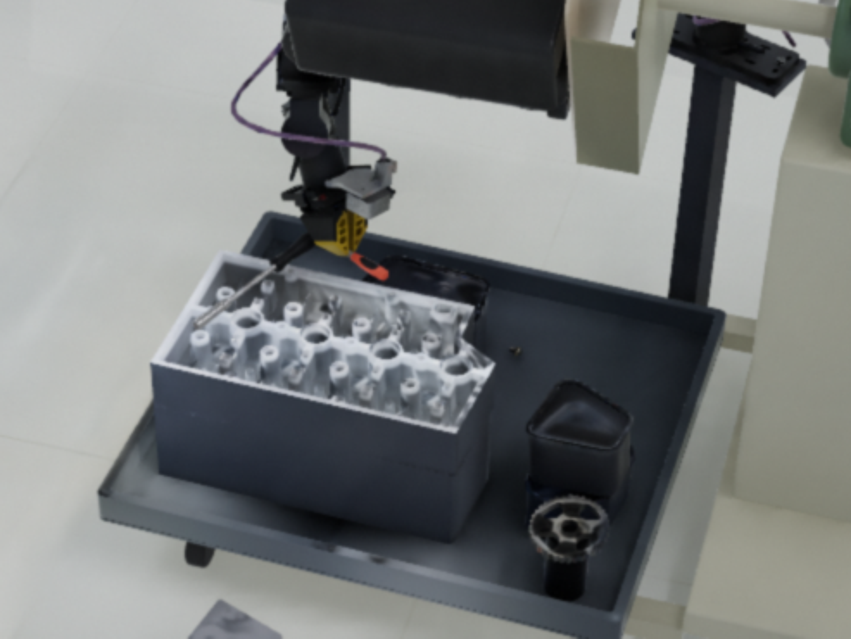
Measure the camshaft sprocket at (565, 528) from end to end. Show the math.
True span: about 9.5 cm
Edge pixels: (528, 528), (609, 528)
Span in the image = 609 - 528 = 81 px
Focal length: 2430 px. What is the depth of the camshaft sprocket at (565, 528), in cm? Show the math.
Depth = focal length * true span / span in the image = 2430 * 9.5 / 81 = 285.0 cm
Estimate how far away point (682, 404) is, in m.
3.168
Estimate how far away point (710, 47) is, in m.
3.043
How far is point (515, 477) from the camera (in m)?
3.051
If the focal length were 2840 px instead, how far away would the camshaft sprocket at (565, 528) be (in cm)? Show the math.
Depth = focal length * true span / span in the image = 2840 * 9.5 / 81 = 333.1 cm
